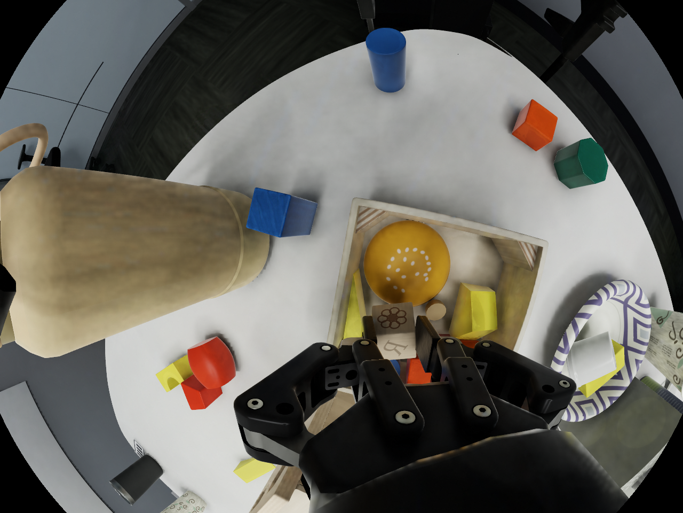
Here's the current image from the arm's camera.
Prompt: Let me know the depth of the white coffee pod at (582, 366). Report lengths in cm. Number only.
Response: 13.9

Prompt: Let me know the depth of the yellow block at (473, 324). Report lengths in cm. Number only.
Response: 16.2

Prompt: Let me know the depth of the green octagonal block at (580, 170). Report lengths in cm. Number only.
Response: 13.4

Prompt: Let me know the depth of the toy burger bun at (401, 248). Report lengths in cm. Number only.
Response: 19.1

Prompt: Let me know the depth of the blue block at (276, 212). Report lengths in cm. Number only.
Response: 16.4

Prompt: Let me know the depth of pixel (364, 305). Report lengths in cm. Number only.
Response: 21.4

